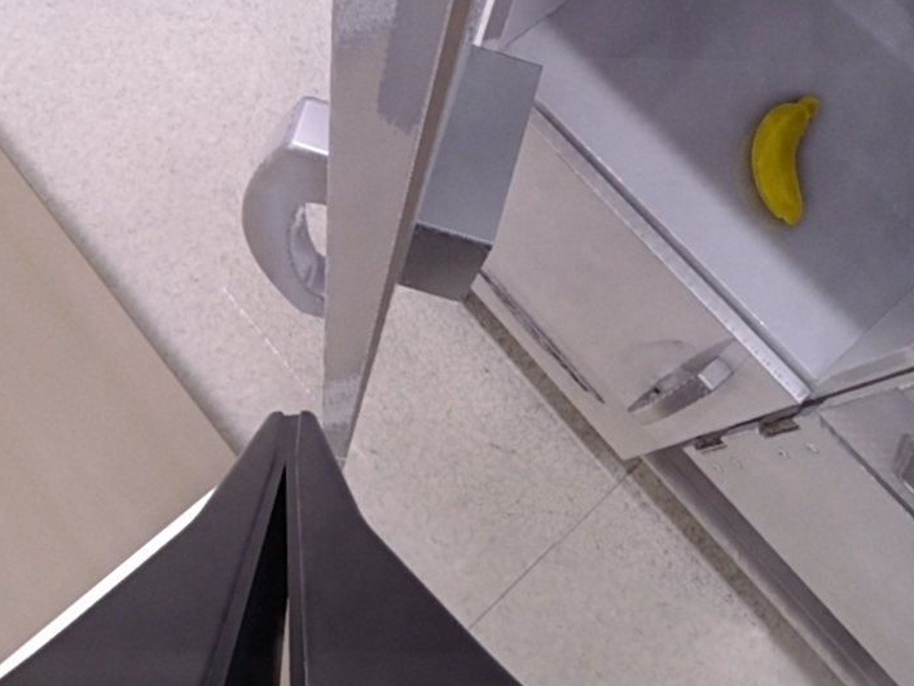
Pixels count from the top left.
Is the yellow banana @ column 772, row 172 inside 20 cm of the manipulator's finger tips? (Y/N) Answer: N.
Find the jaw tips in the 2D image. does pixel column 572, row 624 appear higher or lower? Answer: Lower.
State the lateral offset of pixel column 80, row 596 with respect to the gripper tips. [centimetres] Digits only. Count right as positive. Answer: -11.2
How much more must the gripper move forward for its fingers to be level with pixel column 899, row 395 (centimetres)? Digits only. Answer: 15.1
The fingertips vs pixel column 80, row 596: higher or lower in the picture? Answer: Higher.
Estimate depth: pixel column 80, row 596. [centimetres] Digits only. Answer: 44.6
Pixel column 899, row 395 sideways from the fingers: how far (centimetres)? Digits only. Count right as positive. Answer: +23.9
